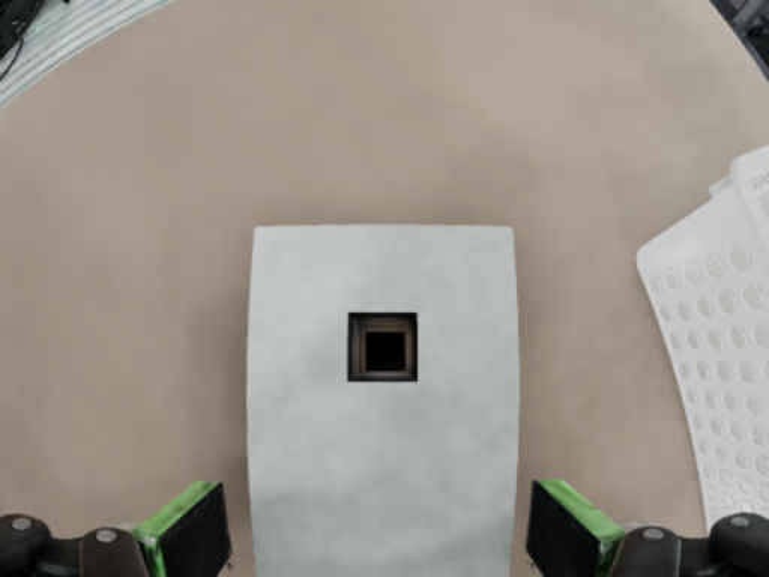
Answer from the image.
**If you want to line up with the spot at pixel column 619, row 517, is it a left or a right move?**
right

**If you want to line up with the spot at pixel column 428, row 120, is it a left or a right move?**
right

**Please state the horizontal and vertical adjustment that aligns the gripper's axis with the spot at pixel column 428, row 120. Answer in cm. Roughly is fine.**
right: 2, up: 14

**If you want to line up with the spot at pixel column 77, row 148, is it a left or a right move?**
left

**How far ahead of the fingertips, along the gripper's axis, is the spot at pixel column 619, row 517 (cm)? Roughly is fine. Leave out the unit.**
2

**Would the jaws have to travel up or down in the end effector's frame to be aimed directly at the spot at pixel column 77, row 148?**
up

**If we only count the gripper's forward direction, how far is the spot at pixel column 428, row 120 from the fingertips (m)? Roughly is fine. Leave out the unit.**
0.03

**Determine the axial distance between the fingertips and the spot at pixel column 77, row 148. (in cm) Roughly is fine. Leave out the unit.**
3

